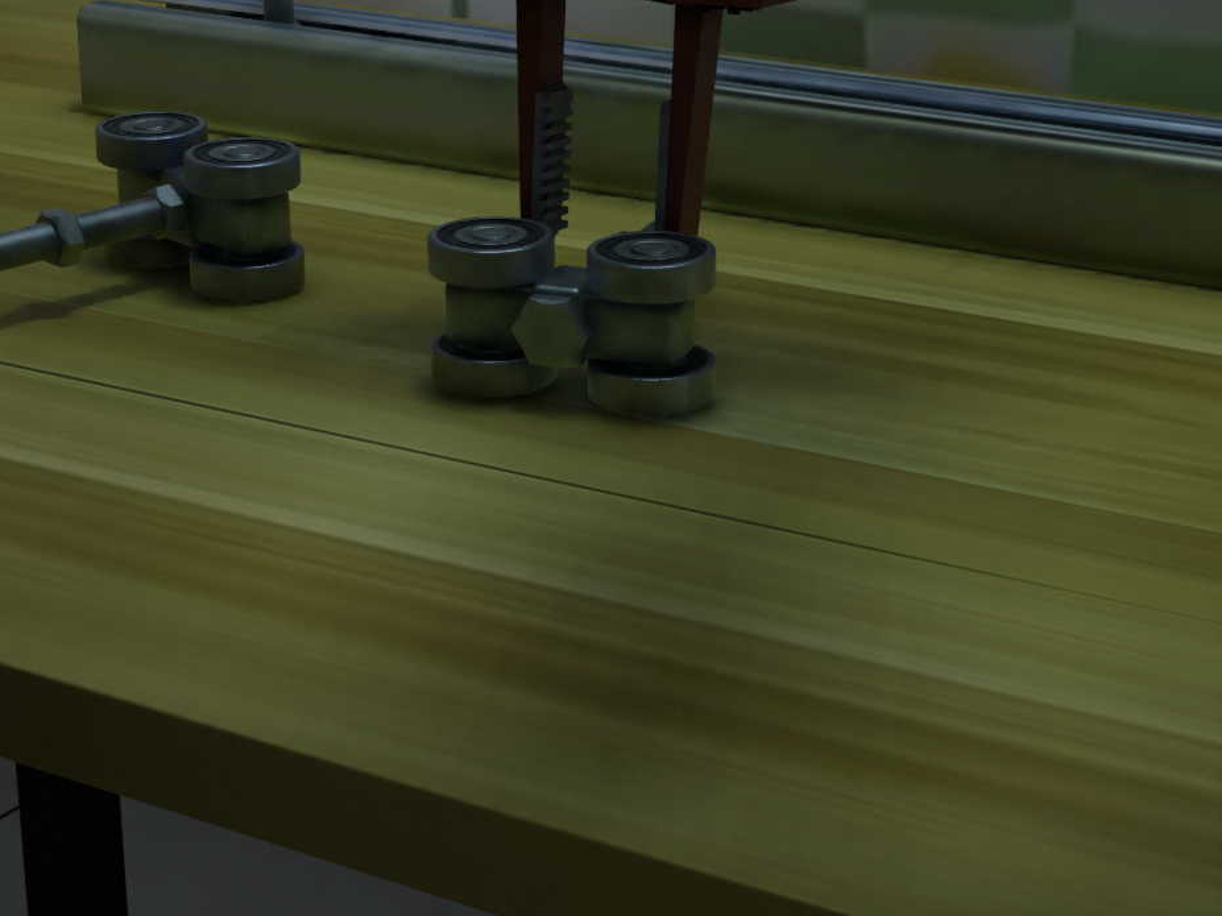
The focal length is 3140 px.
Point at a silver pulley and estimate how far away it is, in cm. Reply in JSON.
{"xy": [529, 314], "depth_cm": 83.5}
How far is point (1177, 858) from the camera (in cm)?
59.8
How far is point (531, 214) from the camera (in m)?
0.877
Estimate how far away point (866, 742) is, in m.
0.648
